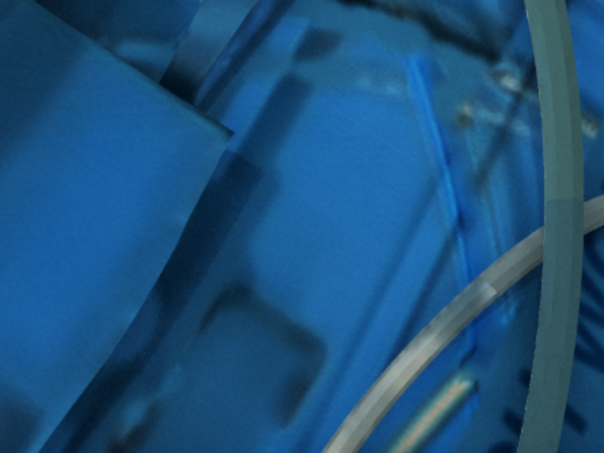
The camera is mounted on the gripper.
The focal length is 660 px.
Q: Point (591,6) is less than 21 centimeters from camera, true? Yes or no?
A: yes
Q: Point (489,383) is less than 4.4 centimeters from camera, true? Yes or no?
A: no
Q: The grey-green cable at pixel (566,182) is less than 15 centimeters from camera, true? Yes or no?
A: yes
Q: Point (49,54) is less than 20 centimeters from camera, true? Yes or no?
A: yes
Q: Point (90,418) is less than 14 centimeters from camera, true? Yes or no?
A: yes
